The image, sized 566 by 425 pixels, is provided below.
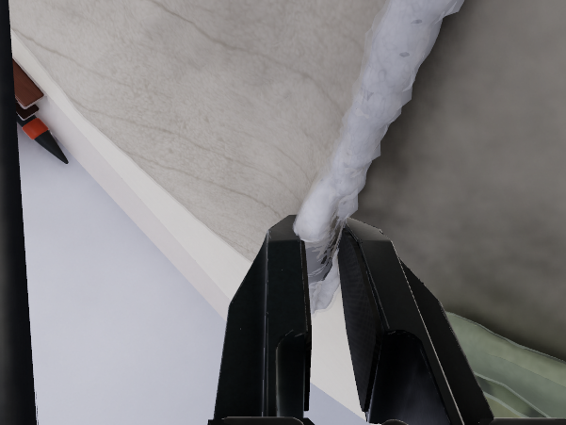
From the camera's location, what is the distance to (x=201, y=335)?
654 mm

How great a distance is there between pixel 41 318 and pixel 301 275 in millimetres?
583

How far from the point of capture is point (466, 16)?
6.1 cm

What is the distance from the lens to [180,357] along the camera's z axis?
635 mm

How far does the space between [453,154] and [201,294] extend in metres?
0.605

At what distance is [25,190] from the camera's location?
0.509 m

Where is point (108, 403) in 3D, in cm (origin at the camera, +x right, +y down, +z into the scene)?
(-26.9, 29.5, 57.6)

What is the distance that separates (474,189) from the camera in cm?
8.5

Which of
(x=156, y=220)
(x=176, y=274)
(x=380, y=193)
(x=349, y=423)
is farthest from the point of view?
(x=349, y=423)

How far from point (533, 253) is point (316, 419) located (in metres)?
0.832

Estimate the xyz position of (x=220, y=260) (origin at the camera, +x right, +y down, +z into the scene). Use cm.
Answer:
(-5.4, 4.2, 32.5)

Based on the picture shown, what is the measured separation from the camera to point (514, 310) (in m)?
0.105

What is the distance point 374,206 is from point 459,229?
2.6 cm

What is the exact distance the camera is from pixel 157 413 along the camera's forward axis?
2.026 feet

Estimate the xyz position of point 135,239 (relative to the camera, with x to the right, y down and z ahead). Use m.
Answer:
(-0.234, 0.043, 0.589)

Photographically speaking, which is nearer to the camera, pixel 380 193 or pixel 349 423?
pixel 380 193

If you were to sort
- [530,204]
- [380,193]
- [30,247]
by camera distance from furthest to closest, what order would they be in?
[30,247]
[380,193]
[530,204]

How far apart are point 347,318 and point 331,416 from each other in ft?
2.754

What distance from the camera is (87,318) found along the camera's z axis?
1.823 ft

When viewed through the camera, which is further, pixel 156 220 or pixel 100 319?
pixel 100 319

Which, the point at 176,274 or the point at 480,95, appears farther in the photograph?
the point at 176,274

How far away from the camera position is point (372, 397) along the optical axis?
7.4 cm

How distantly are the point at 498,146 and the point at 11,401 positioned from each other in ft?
0.266
